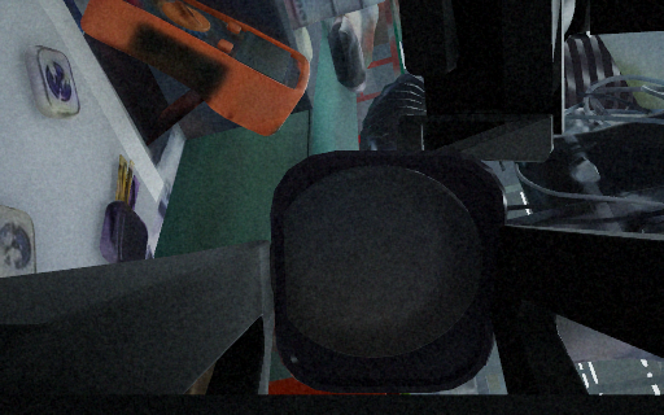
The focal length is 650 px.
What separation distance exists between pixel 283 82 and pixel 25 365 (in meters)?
0.50

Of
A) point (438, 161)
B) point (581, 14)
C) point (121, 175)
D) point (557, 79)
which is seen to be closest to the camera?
point (438, 161)

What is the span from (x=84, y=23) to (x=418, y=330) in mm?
446

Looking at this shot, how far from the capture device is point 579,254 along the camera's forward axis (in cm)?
6.9

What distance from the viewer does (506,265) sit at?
95 mm

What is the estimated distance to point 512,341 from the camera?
9.1 centimetres

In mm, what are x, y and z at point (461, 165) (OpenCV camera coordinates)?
(19, -6, 95)

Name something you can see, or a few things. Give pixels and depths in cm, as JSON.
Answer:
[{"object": "white case", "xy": [64, 99], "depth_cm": 42.2}, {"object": "dark rounded block", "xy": [119, 221], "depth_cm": 45.3}, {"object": "dark grey cover", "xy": [405, 262], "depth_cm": 10.1}, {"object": "orange multimeter", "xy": [258, 94], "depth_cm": 49.7}]

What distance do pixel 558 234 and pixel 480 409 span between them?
55 millimetres

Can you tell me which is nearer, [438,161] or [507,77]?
[438,161]

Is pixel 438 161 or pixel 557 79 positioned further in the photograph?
pixel 557 79

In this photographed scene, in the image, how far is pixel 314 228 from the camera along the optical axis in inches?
3.88

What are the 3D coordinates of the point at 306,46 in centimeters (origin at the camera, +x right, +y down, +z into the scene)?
(-2.3, -14.8, 59.7)

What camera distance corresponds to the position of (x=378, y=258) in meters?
0.10

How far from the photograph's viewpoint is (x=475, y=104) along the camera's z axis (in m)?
0.31

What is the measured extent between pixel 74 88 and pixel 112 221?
9.3 centimetres

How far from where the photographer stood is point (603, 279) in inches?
2.51

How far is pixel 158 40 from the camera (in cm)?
48.0
